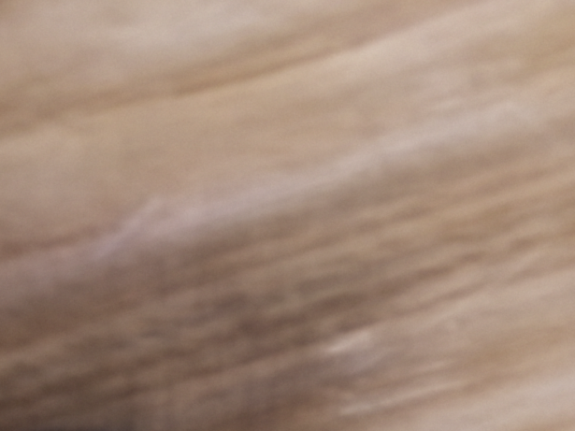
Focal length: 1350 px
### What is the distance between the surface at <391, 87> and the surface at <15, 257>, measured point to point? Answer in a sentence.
The direct distance between the surface at <391, 87> and the surface at <15, 257> works out to 5.6 centimeters.

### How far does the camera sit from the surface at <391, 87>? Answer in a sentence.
The surface at <391, 87> lies at roughly 16.4 centimeters from the camera.

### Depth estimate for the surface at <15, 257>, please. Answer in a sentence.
In camera coordinates, the surface at <15, 257> has a depth of 18.0 centimeters.

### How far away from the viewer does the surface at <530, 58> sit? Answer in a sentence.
The distance from the camera to the surface at <530, 58> is 16.2 centimeters.

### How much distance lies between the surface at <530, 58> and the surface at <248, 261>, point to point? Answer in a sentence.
The 3D distance between the surface at <530, 58> and the surface at <248, 261> comes to 4.6 centimeters.

